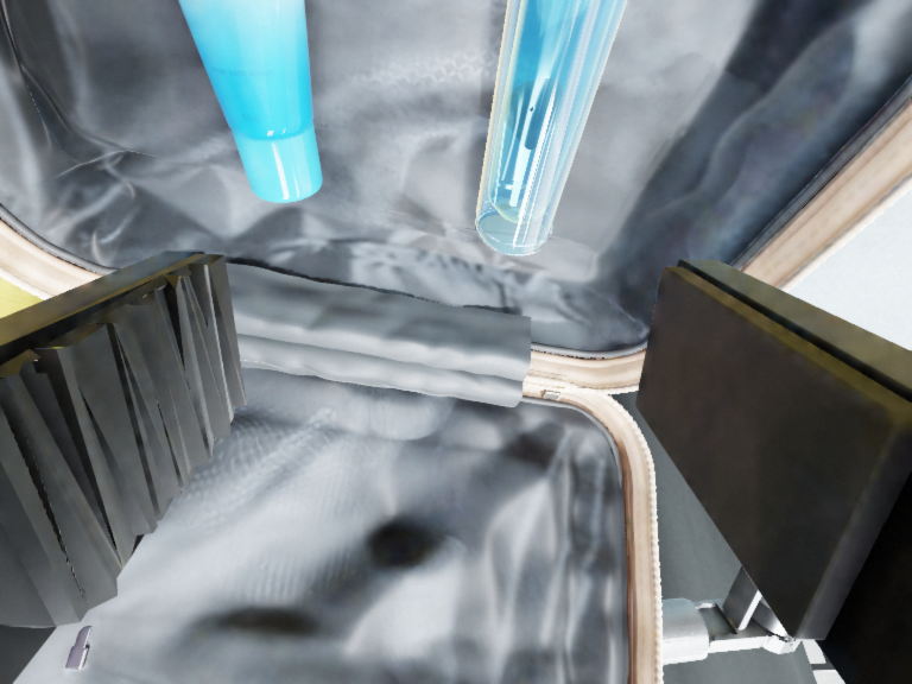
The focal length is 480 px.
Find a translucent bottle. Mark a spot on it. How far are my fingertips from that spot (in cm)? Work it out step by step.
Where the fingertips would meet: at (443, 337), depth ≈ 8.3 cm
Translucent bottle: at (565, 76), depth ≈ 15.0 cm
Forward = object depth − fingertip depth = 15.0 − 8.3 = 6.7 cm
Right of the fingertips ≈ 3.7 cm
Down from the fingertips ≈ -8.3 cm
Distance = √(forward² + right² + down²) = √(6.7² + 3.7² + (-8.3)²) = 11.3 cm
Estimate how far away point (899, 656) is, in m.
0.04
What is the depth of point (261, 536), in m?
0.21
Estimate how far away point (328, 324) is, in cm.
21.2
